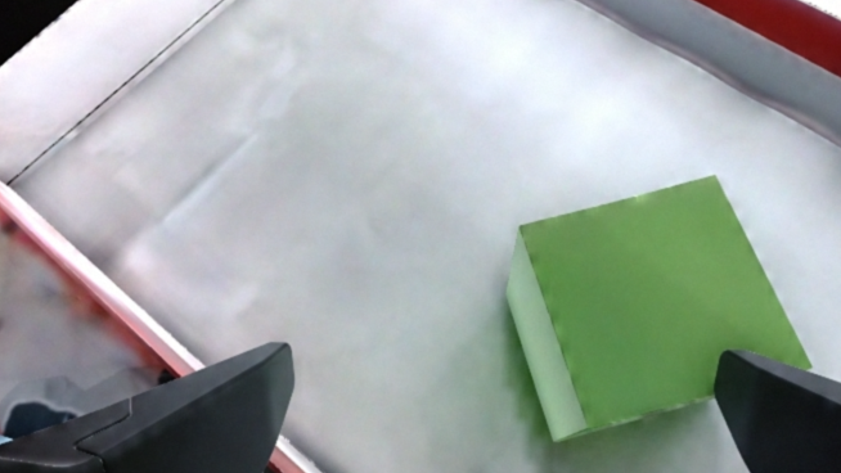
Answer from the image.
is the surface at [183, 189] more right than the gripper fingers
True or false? false
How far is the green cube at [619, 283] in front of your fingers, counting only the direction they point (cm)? 4.3 cm
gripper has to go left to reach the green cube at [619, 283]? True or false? false
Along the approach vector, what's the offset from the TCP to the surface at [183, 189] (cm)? 13.1 cm
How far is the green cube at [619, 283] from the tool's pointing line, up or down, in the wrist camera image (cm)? 0.5 cm up
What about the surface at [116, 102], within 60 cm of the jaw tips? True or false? true
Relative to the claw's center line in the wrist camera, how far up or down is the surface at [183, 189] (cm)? 1.5 cm up
